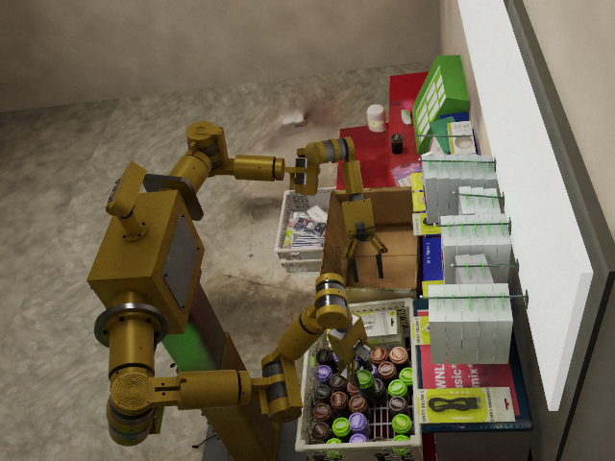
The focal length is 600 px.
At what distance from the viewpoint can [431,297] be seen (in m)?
1.26

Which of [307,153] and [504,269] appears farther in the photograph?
[307,153]

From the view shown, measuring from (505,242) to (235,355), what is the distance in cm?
107.3

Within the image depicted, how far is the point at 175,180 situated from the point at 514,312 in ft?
3.34

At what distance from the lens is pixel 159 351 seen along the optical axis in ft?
9.64

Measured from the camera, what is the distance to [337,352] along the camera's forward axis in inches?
56.13

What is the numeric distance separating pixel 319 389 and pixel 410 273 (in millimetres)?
532

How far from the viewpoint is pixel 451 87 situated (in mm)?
2247

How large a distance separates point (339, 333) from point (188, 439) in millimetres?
1499

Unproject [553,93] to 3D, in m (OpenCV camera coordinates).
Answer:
(0.446, -0.249, 1.094)

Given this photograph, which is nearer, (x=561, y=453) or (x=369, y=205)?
(x=561, y=453)

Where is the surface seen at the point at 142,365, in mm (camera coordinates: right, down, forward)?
(-376, 308, 1373)

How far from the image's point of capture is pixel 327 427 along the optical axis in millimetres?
1613

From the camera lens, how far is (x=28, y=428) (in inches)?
109.16

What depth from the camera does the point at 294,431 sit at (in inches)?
98.80

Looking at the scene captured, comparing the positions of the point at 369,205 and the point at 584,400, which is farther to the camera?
the point at 369,205

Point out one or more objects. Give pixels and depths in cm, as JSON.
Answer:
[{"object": "green-lidded canister", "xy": [366, 386], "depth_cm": 153.7}, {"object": "white basket", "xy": [416, 444], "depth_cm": 144.6}, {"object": "green display carton", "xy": [447, 100], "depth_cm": 221.1}]

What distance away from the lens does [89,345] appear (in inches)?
119.91
